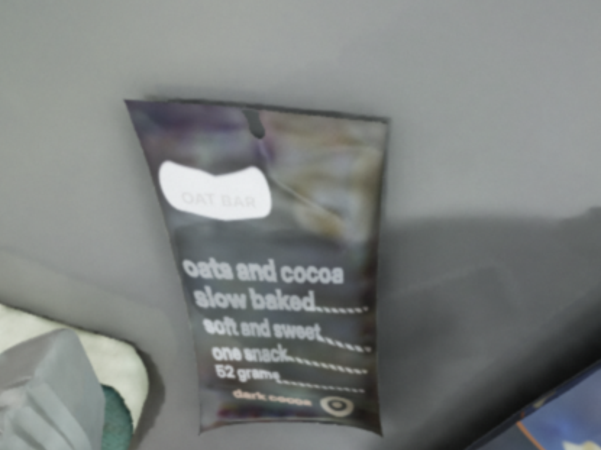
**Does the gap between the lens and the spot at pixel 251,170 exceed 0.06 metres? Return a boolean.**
true

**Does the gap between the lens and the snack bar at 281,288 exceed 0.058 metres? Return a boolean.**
true

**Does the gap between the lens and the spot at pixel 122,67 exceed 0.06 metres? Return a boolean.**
true

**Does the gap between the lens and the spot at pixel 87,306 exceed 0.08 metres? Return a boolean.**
true

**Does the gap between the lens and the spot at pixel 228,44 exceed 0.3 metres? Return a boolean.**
false

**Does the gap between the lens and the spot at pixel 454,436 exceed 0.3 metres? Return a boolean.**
false

